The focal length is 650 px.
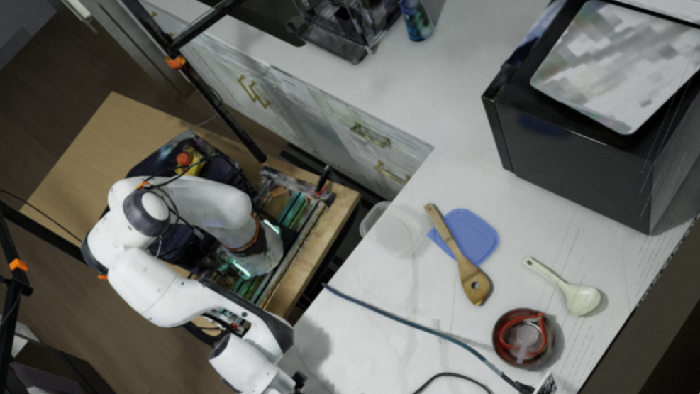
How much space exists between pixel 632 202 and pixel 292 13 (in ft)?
5.54

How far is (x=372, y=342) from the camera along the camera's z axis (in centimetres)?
155.7

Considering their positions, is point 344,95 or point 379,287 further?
point 344,95

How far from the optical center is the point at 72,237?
91.06 inches

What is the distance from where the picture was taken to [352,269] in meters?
1.67

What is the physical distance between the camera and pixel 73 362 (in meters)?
2.77

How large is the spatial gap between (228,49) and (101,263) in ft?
4.08

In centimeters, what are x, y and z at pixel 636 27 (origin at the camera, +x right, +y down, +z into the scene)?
(56.7, -33.5, 129.4)

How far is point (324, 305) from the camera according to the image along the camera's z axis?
165.0cm

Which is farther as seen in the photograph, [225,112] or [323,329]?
[225,112]

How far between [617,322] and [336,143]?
133.7 cm

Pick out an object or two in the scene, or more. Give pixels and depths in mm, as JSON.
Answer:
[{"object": "clear plastic container", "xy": [386, 225], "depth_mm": 1698}, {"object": "cabinet door", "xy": [293, 118], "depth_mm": 2621}, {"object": "power cable", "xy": [519, 386], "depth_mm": 1171}, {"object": "tray", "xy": [603, 73], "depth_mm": 1270}, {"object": "wooden spatula", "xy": [468, 279], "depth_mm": 1533}]

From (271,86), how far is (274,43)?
10.56 inches

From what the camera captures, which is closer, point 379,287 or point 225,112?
point 379,287

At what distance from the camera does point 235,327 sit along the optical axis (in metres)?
1.88

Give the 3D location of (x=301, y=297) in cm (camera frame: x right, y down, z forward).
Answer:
(-19.0, 39.5, 258.2)

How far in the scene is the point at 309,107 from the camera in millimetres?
2318

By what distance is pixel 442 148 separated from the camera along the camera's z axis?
175.4 cm
